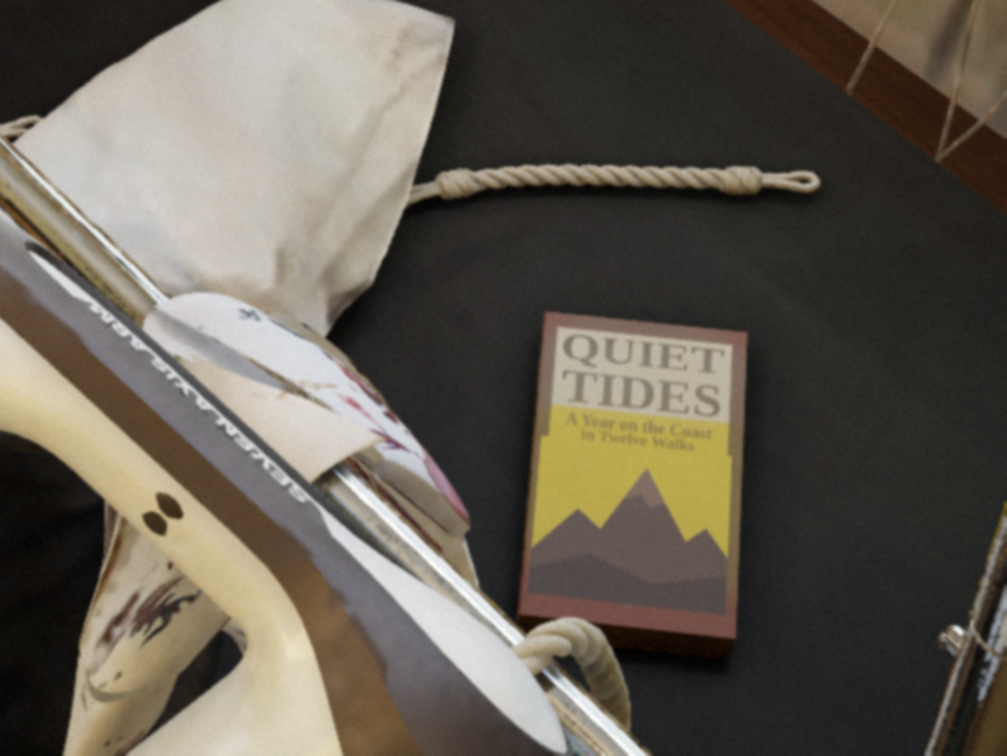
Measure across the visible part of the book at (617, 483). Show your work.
Physical size ≈ 10.5 cm
Edges: (530, 476), (740, 494)
Size in the image = √((740 − 530)² + (494 − 476)²) = 211 px
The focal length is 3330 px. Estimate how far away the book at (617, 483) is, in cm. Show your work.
Distance from the camera = focal length × physical size ÷ size in the image = 3330 × 10.5 ÷ 211 = 165.7 cm
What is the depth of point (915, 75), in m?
2.462
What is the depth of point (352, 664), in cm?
90.6
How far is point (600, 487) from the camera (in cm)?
166.7
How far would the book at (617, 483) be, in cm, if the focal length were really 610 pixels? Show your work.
Distance from the camera = focal length × physical size ÷ size in the image = 610 × 10.5 ÷ 211 = 30.4 cm
